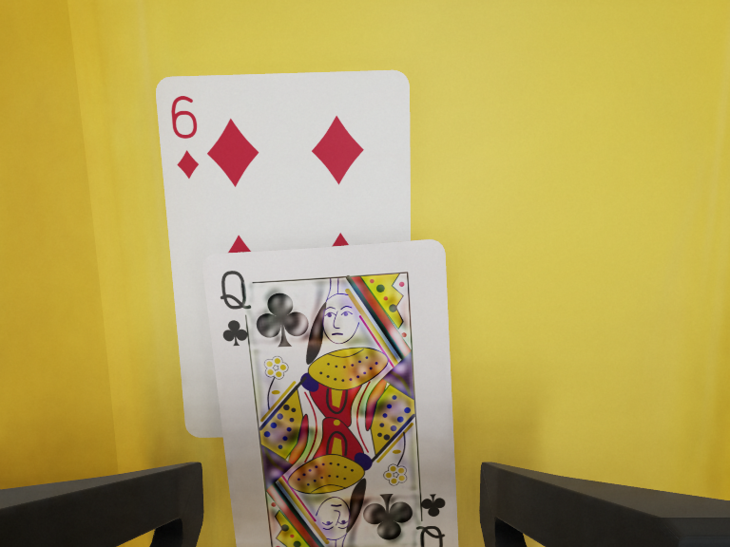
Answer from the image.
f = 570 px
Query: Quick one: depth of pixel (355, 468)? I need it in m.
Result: Pixel (355, 468) lies at roughly 0.135 m from the camera.
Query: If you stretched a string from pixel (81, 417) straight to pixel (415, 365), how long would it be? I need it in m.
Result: Taking depth into account, pixel (81, 417) and pixel (415, 365) are 0.070 m apart.
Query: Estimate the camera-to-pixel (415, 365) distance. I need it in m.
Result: The z-distance from the camera to pixel (415, 365) is 0.130 m.
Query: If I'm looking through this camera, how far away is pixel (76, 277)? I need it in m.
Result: The estimated depth of pixel (76, 277) from the camera is 0.107 m.
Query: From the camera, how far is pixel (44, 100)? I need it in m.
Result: The depth of pixel (44, 100) is 0.097 m.
